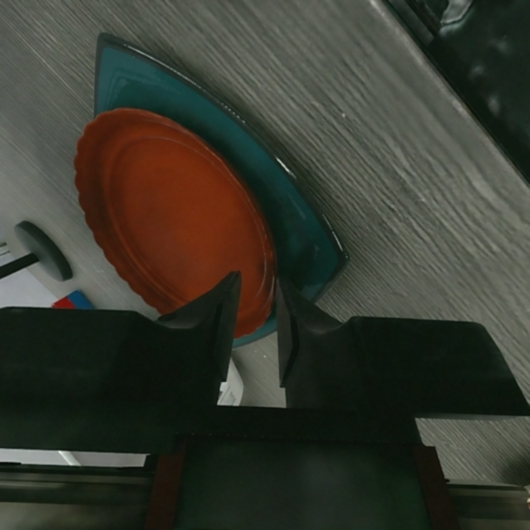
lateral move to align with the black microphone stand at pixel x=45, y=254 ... 13 in left
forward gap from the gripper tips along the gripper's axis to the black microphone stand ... 6 in
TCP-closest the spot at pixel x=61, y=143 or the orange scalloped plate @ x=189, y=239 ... the orange scalloped plate @ x=189, y=239
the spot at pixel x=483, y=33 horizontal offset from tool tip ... 3 in right
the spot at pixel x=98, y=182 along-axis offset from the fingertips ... 3 in
